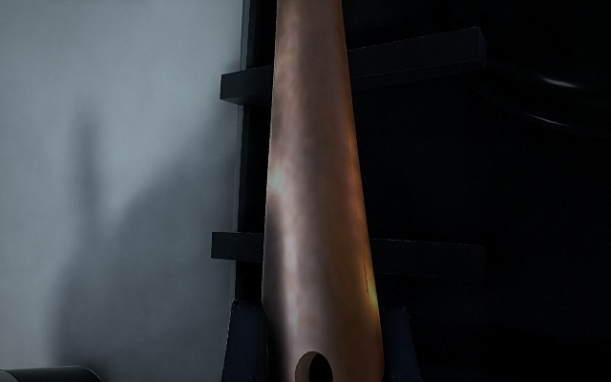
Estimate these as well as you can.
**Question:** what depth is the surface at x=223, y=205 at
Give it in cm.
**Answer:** Roughly 21cm from the viewpoint.

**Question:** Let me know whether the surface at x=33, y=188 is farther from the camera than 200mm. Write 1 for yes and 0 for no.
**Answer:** 1

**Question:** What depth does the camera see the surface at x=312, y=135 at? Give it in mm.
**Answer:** I'd estimate 93mm.

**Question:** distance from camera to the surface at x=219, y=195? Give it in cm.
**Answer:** Around 21cm.

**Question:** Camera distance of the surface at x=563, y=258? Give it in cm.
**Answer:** Around 15cm.

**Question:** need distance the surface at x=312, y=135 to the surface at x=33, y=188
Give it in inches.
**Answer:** They're about 11in apart.

